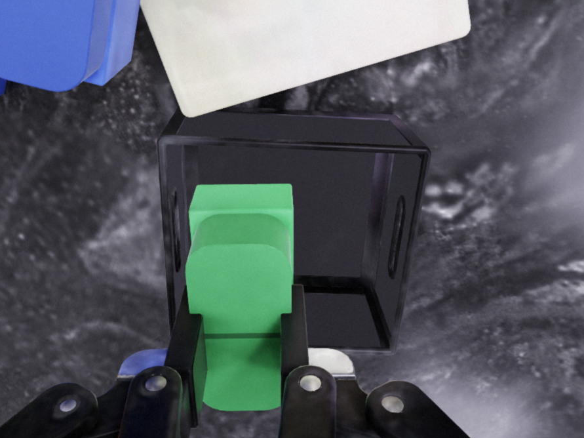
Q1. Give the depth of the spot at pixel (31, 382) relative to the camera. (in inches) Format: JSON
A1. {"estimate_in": 13}

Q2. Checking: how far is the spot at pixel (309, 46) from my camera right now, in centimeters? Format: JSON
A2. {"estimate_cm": 19}

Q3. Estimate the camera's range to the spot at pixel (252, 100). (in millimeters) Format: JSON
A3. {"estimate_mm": 259}

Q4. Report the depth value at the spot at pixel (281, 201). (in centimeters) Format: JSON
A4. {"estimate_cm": 16}

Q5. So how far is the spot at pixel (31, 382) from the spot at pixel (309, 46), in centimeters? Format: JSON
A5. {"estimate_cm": 28}

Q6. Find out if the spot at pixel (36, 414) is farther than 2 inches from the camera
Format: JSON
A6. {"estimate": true}

